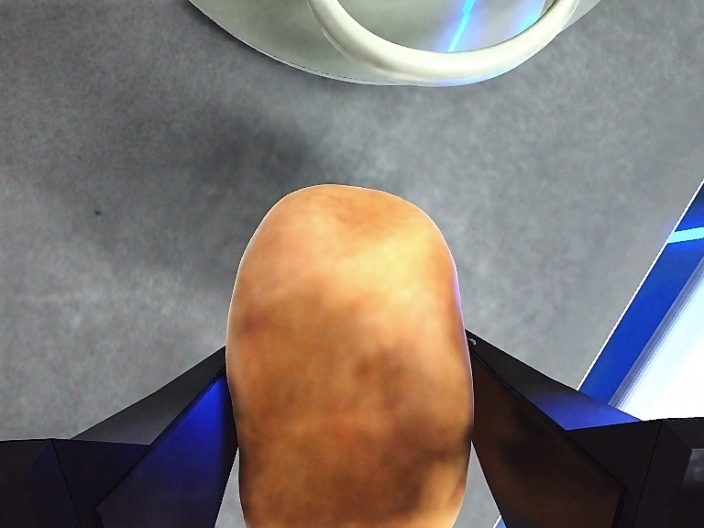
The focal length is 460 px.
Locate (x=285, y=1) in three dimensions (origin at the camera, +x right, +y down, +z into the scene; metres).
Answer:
(-0.021, -0.083, 0.143)

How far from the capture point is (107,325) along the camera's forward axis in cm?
22.7

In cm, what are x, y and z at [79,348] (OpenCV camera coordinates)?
(-13.6, 4.2, 22.7)

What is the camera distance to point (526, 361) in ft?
0.756

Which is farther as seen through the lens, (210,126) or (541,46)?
(210,126)

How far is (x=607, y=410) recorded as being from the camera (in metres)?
0.081

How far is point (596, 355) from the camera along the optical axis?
231 millimetres

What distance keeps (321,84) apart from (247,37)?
52 mm

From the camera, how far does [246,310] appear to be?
9.4cm

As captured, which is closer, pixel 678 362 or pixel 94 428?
pixel 94 428

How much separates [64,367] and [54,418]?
1.04 inches

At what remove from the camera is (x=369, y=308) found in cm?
8.6

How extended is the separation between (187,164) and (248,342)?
6.30 inches

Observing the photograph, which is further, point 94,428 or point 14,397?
point 14,397

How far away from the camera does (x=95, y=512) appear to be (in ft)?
0.198

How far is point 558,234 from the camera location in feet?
0.751

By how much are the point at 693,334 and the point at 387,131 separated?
0.184m
